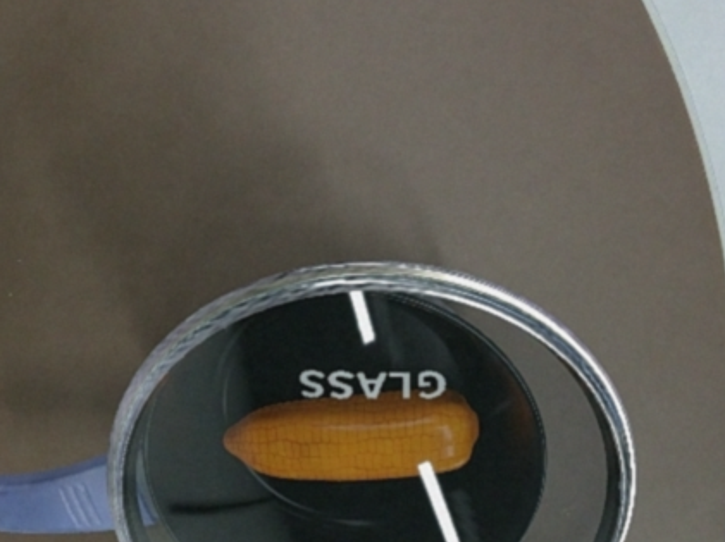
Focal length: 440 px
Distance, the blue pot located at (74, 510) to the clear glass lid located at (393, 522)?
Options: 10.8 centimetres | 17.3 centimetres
17.3 centimetres
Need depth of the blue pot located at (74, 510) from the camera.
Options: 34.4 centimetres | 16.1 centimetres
16.1 centimetres
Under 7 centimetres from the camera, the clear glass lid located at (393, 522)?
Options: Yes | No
No
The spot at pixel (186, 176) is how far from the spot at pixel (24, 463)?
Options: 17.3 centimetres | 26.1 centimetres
26.1 centimetres
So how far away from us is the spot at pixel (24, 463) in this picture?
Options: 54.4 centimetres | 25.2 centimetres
25.2 centimetres
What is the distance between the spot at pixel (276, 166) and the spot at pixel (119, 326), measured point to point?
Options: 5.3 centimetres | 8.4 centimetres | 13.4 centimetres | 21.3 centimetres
13.4 centimetres
